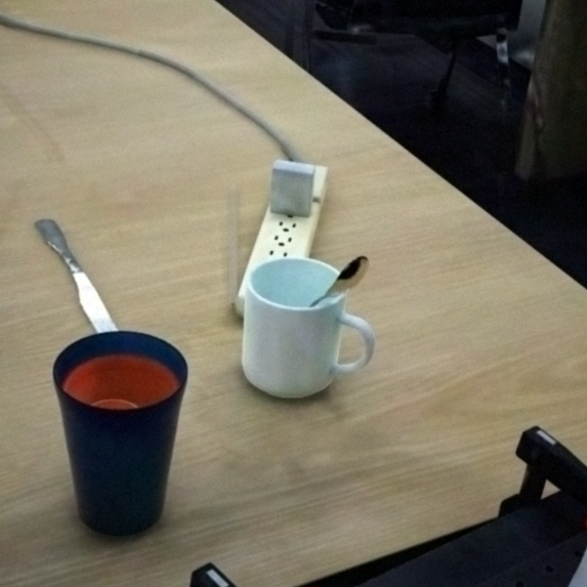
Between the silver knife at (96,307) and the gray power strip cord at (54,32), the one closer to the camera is the silver knife.
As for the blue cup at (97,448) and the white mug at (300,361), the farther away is the white mug.
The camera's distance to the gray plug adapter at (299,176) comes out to 112.0 centimetres.
